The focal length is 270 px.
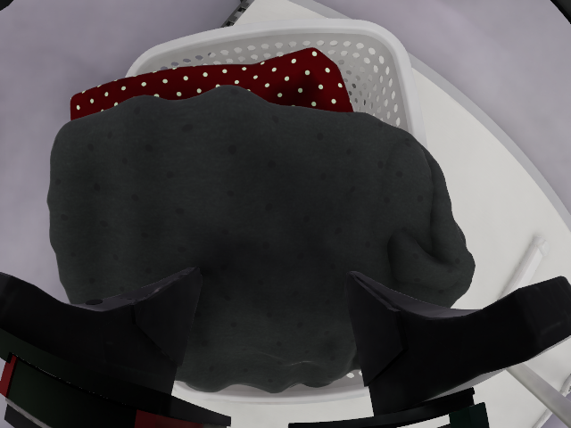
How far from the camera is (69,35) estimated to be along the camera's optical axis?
13.9 cm

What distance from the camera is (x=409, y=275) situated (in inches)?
6.50

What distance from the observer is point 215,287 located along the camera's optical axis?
15.9 cm

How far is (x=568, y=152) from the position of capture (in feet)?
0.658

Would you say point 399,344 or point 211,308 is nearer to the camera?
point 399,344

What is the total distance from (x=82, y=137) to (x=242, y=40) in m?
0.162

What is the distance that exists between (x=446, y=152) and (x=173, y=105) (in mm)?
317

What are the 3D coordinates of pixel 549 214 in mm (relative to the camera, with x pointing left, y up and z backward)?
(-443, -1, -290)

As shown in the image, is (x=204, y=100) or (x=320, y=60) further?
(x=320, y=60)

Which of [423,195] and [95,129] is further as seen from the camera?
[423,195]

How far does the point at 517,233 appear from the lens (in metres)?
0.295

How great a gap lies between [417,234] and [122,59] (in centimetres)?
33.0

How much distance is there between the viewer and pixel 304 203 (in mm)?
155

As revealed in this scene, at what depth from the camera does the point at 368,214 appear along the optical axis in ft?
0.535

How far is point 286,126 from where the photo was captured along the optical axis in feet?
0.451

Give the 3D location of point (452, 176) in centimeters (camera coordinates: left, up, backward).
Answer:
(-21.6, 4.9, -29.5)

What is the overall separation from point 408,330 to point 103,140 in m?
0.166
